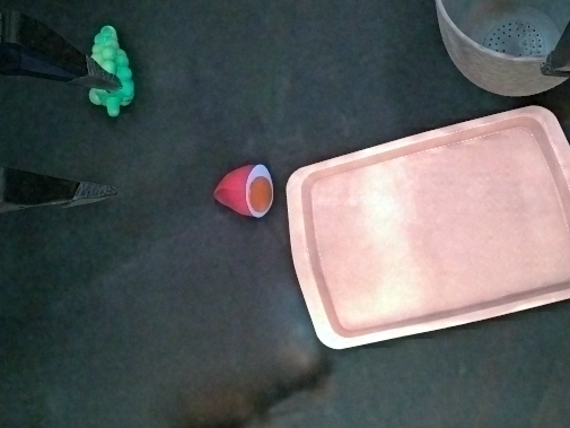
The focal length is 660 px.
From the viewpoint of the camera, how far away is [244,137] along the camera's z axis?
0.561 m

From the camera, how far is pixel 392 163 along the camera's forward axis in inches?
20.61

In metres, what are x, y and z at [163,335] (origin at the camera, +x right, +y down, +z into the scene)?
(-0.099, 0.100, 0.539)

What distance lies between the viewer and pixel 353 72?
55.0 centimetres

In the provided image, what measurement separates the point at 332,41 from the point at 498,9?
138mm

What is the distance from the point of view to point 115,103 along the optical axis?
57.0 cm

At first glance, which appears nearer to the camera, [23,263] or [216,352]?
[216,352]

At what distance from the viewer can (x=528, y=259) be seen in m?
0.483

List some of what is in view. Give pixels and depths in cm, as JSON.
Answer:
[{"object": "red fruit", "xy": [233, 191], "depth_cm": 51.9}, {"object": "rectangular tray", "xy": [467, 223], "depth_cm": 49.9}]

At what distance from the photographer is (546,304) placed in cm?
47.5

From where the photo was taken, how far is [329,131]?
544 mm

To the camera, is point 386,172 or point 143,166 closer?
point 386,172

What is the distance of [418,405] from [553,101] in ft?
0.842

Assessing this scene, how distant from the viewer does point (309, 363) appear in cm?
50.6

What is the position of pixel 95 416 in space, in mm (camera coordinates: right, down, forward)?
(-154, 164, 538)

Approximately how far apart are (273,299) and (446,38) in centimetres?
23.6

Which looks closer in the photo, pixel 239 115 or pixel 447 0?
pixel 447 0

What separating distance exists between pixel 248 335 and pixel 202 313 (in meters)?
0.044
